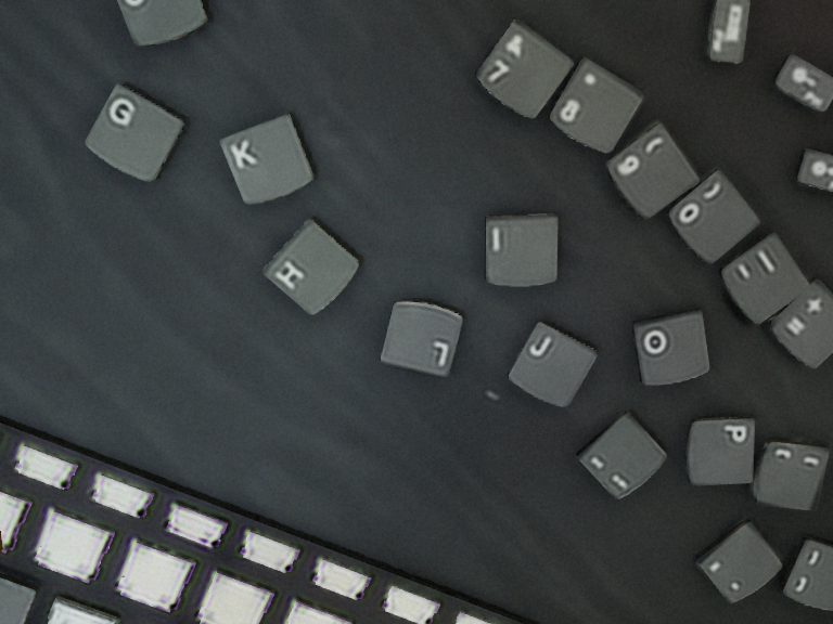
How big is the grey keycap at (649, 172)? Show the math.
Actual size ≈ 1.6 cm
Edge pixels: (620, 194), (681, 150)
Size in pixels = √((681 - 620)² + (194 - 150)²) = 75 px
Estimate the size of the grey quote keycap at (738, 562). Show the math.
Actual size ≈ 1.5 cm
Edge pixels: (712, 582), (766, 543)
Size in pixels = √((766 - 712)² + (582 - 543)²) = 67 px
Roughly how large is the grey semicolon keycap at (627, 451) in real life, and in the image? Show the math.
Actual size ≈ 1.5 cm
Edge pixels: (596, 479), (648, 433)
Size in pixels = √((648 - 596)² + (479 - 433)²) = 69 px
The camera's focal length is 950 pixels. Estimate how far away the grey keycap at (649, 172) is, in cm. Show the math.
Distance = focal length · actual size / size in pixels = 950 · 1.6 / 75 = 20.3 cm
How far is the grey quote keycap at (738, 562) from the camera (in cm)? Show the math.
Distance = focal length · actual size / size in pixels = 950 · 1.5 / 67 = 21.3 cm
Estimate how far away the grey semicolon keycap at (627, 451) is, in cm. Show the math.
Distance = focal length · actual size / size in pixels = 950 · 1.5 / 69 = 20.7 cm
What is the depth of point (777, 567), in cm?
22.0
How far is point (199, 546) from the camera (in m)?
0.21
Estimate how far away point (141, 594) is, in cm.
21.1
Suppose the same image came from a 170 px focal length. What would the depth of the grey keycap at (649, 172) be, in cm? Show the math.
Distance = focal length · actual size / size in pixels = 170 · 1.6 / 75 = 3.6 cm
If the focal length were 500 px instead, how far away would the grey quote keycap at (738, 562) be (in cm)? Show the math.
Distance = focal length · actual size / size in pixels = 500 · 1.5 / 67 = 11.2 cm
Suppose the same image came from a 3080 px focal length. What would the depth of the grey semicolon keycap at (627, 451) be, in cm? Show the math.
Distance = focal length · actual size / size in pixels = 3080 · 1.5 / 69 = 67.0 cm
